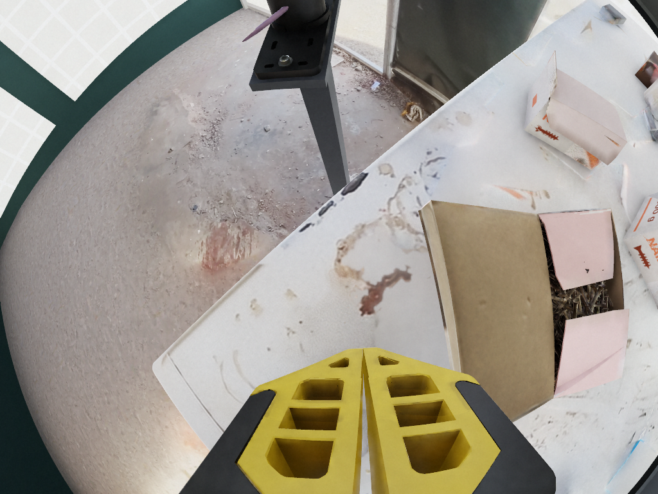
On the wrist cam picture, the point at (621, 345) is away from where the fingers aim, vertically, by 43 millimeters down.
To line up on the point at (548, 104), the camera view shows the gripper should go up.
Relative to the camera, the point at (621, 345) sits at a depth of 124 millimeters.
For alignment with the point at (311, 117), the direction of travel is left.
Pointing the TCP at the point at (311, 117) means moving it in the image up.
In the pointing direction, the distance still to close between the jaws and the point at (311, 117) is 424 millimeters.
